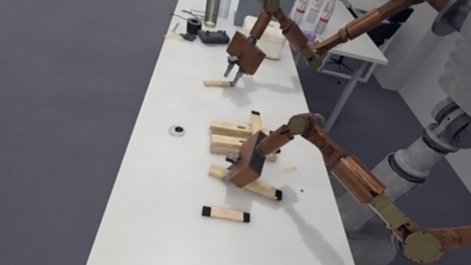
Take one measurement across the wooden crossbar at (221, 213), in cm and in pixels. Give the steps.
Actual size ≈ 13.8 cm
Opposite edges: (202, 210), (250, 218)
Size in pixels = √((250 − 202)² + (218 − 210)²) = 49 px
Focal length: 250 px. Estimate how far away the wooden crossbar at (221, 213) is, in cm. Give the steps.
Distance = focal length × actual size ÷ size in pixels = 250 × 13.8 ÷ 49 = 70.4 cm
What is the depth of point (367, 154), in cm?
224.1
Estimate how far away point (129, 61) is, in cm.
242.1
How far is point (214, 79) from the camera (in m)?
1.132
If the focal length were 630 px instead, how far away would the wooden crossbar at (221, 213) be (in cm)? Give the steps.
Distance = focal length × actual size ÷ size in pixels = 630 × 13.8 ÷ 49 = 177.4 cm
